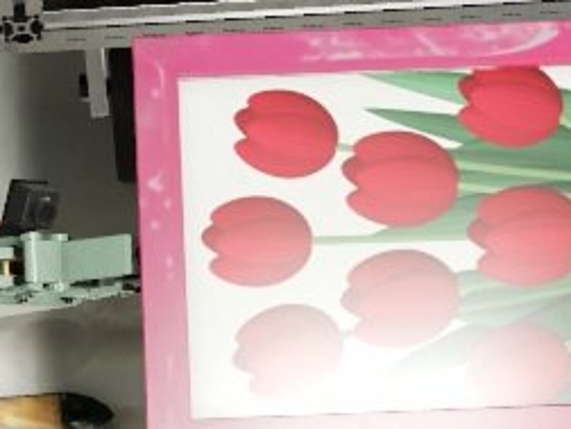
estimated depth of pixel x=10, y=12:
2.0 meters
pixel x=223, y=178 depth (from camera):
1.7 meters
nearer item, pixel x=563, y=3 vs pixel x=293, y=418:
pixel x=293, y=418
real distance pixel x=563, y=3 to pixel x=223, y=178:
0.4 meters
